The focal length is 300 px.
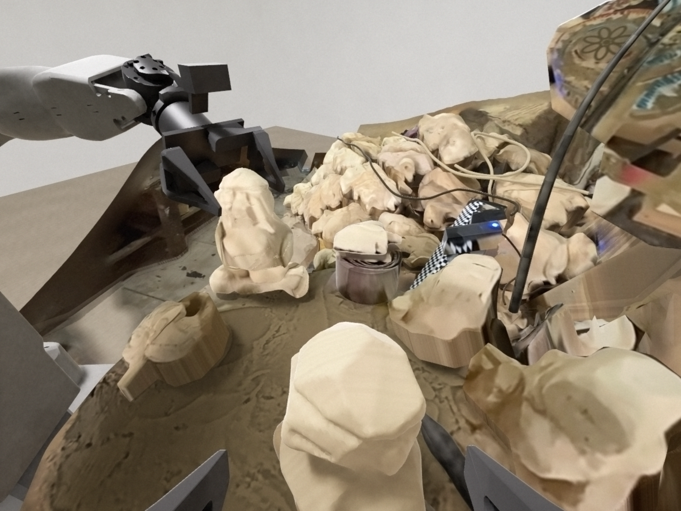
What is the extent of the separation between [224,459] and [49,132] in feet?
1.96

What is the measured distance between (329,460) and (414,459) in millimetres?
57

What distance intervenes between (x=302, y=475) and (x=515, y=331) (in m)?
0.35

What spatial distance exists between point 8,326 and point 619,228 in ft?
3.05

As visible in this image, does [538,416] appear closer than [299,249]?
Yes

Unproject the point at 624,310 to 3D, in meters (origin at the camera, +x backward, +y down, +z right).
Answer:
(-0.461, 0.085, 0.440)

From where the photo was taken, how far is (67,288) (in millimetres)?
1222

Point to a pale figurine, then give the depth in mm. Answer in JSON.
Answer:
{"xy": [368, 421], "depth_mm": 122}

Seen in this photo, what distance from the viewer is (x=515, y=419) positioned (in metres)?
0.25

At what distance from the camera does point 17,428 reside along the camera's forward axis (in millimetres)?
415

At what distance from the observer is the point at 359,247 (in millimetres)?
379

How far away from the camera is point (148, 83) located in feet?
1.21

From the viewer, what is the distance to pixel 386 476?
14.9cm

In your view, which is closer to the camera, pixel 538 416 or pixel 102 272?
pixel 538 416

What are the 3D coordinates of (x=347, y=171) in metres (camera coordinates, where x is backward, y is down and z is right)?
(-0.637, -0.181, 0.015)

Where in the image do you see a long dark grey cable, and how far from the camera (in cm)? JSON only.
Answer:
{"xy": [573, 123], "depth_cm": 23.1}

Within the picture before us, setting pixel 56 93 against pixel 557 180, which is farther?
pixel 557 180

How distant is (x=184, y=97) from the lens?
14.62 inches

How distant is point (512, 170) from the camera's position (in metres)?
0.65
